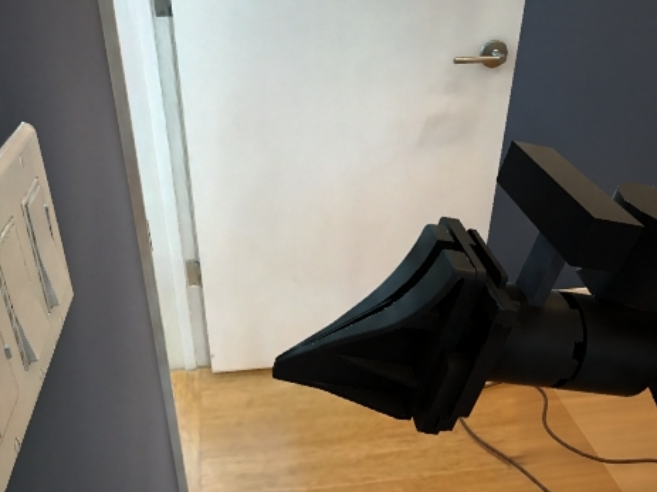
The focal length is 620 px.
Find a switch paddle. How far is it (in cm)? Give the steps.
Position in the image: (51, 274)
Opposite edges: (33, 191), (61, 300)
Size in pixels = √((61 - 33)² + (300 - 191)²) = 113 px
Actual size ≈ 6.1 cm
Depth = focal length × actual size / size in pixels = 620 × 6.1 / 113 = 33.5 cm
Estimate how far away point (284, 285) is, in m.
1.762
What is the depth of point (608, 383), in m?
0.345
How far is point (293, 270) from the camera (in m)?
1.739
